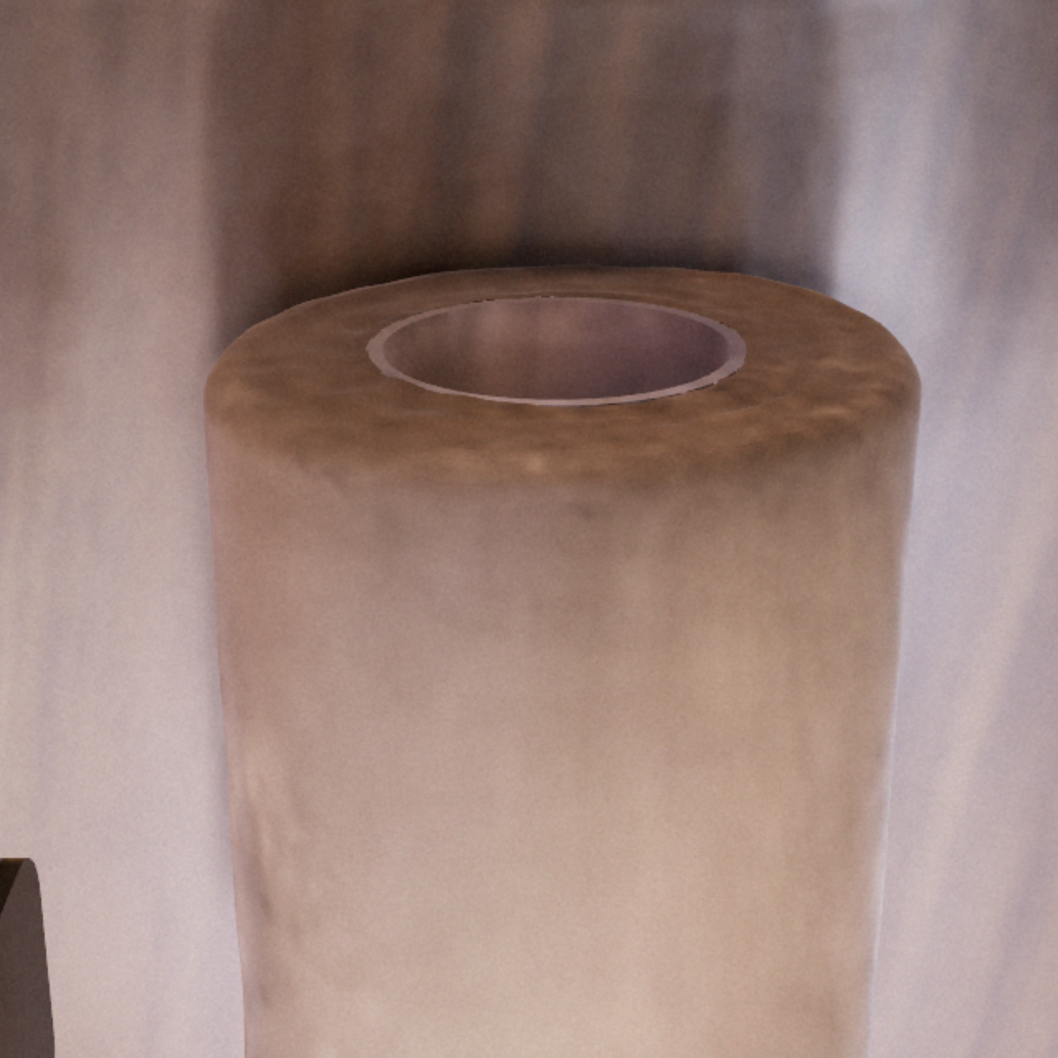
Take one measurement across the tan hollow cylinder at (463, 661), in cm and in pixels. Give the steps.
Physical size: about 5.4 cm
Endpoints: (218, 661), (900, 661)
Size in pixels = 900 - 218 = 682 px
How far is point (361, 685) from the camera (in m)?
0.15
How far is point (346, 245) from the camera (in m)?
0.19
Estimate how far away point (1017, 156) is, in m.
0.19
